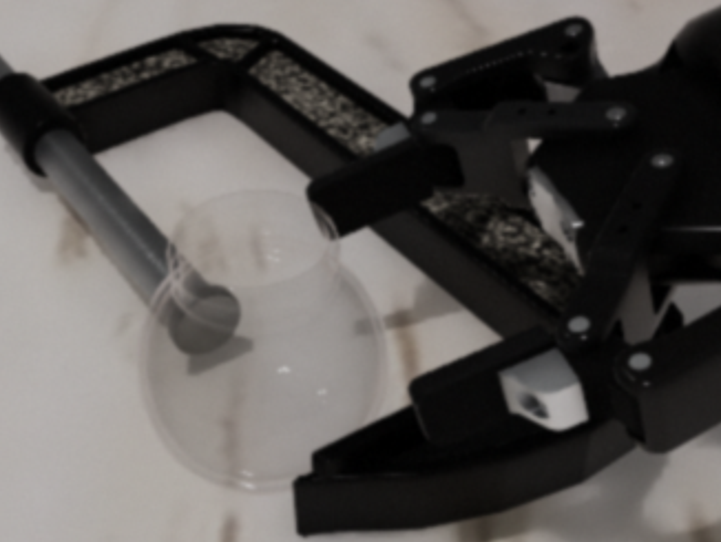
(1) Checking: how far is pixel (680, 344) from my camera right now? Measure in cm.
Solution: 29.6 centimeters or so.
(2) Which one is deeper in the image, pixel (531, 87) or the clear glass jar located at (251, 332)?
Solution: Pixel (531, 87) lies farther out.
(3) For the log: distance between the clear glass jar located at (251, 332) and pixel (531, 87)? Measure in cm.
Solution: ~14.3 centimeters
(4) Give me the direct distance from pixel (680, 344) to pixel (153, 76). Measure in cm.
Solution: The distance is about 28.9 centimeters.
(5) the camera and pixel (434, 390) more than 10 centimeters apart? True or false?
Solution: True
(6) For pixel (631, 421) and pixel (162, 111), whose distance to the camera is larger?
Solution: That would be pixel (162, 111).
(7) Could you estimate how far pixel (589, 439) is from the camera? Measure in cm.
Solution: Estimated at 35.7 centimeters.
